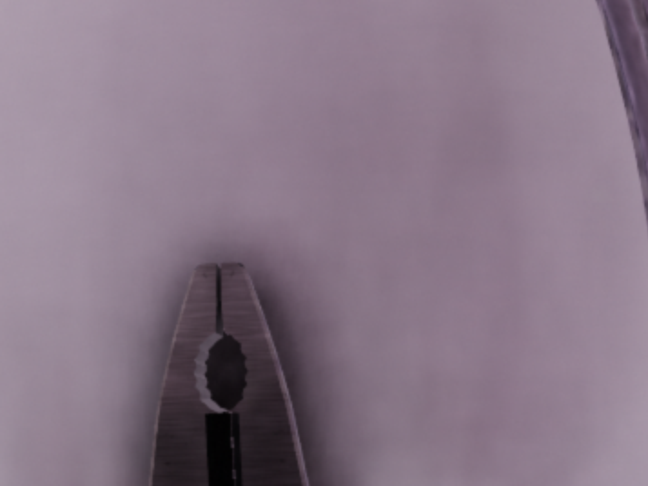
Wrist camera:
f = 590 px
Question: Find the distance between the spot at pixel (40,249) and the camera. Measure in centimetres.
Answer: 12.4

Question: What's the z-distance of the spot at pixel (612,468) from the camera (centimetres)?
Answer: 11.4

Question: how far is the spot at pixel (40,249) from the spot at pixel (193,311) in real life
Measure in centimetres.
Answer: 4.6

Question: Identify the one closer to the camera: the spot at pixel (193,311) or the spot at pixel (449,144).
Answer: spot at pixel (193,311)

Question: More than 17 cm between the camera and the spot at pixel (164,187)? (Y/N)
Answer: N

